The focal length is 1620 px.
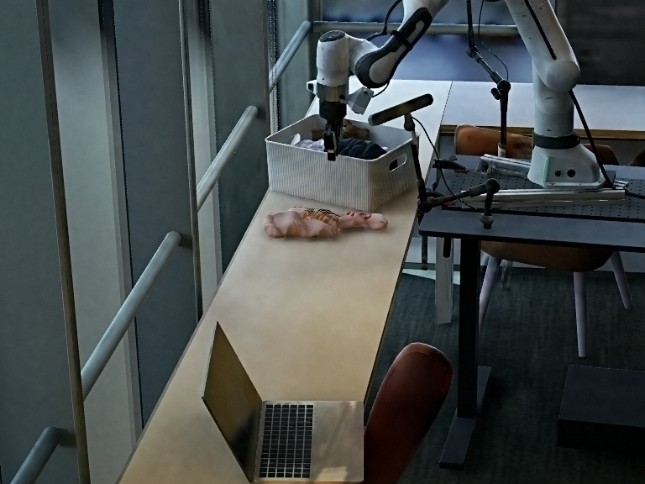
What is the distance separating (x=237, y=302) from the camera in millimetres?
4076

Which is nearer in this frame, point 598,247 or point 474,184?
point 598,247

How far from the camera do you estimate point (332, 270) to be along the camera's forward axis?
4251 millimetres

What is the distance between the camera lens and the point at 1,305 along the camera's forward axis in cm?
306.0

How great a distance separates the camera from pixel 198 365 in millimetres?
3766

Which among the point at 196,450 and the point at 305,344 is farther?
the point at 305,344

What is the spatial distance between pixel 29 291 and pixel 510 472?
2.099 meters

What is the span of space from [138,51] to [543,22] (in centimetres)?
117.5

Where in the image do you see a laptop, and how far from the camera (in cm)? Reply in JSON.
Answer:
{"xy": [295, 441], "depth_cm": 340.6}

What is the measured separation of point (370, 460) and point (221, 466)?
33.9 centimetres

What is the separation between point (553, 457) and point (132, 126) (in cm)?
170.2

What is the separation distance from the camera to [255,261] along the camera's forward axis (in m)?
4.312

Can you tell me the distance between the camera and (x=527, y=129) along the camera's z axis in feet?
17.305

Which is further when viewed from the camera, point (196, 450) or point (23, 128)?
point (196, 450)

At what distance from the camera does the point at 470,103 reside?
18.071 feet

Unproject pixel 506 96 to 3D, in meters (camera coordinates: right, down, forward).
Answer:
(0.556, -0.441, 4.907)

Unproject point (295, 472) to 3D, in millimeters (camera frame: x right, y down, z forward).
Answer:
(-55, 468, 3290)

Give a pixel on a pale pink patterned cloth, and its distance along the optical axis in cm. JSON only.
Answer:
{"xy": [275, 228], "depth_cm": 444.1}

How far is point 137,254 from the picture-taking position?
4.088 meters
